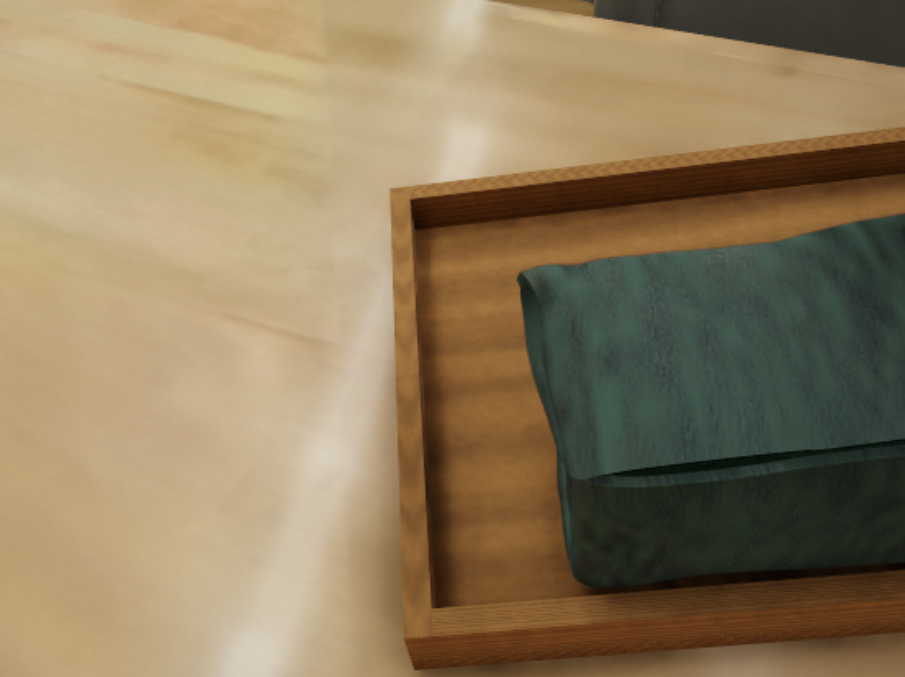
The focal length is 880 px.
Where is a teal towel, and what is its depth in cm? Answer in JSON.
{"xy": [856, 332], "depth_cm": 20.3}
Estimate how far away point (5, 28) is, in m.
0.534
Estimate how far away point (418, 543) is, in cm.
26.1
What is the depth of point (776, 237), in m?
0.340
